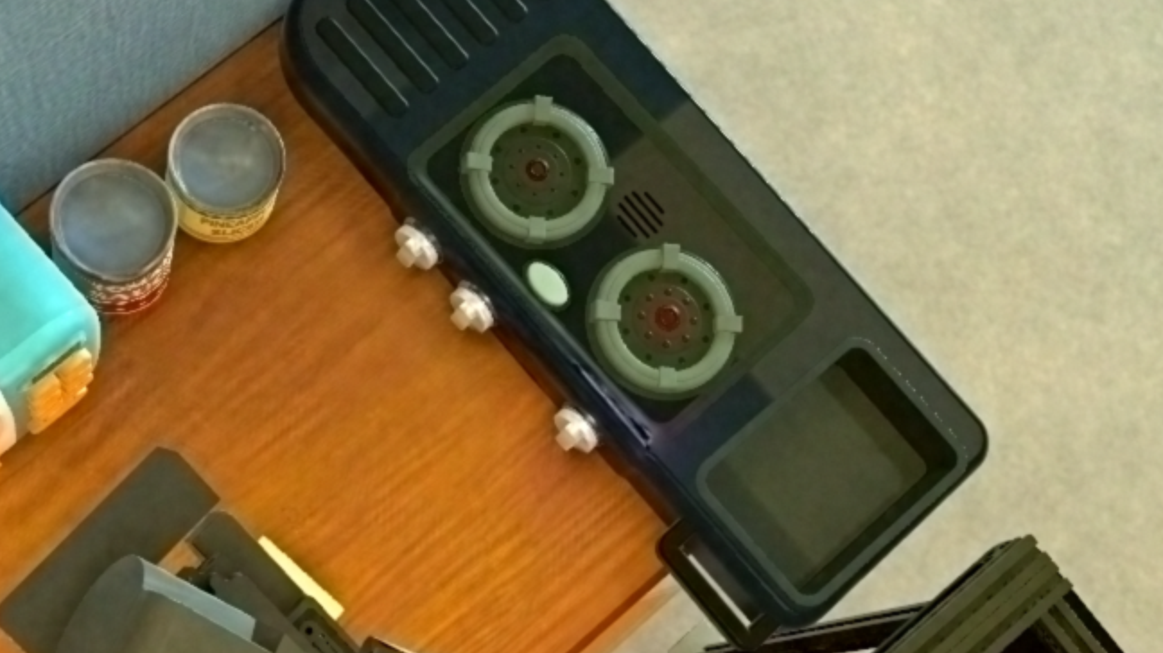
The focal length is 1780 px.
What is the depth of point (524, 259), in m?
1.01
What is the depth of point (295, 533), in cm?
100.8
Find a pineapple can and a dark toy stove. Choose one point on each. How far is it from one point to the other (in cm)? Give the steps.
Pineapple can: at (223, 149), depth: about 99.3 cm
Dark toy stove: at (688, 313), depth: about 101.9 cm
Gap across the image: about 27.9 cm
Depth gap = 101.9 - 99.3 = 2.6 cm
Total distance = sqrt(gap across the image^2 + depth gap^2) = sqrt(27.9^2 + 2.6^2) = 28.0 cm
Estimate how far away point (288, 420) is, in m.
1.02
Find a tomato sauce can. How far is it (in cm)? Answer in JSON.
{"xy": [133, 243], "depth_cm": 95.2}
